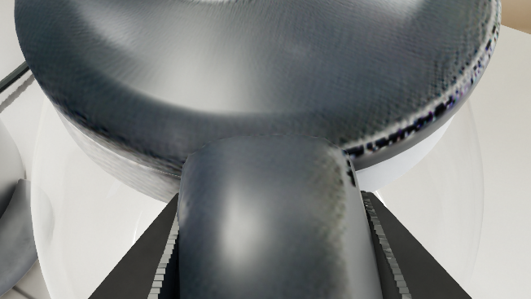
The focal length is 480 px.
the depth at the black power cord located at (20,71)? (Unit: centimeters)
30.0 centimetres
gripper to the black power cord located at (20,71): go left or go right?
Left
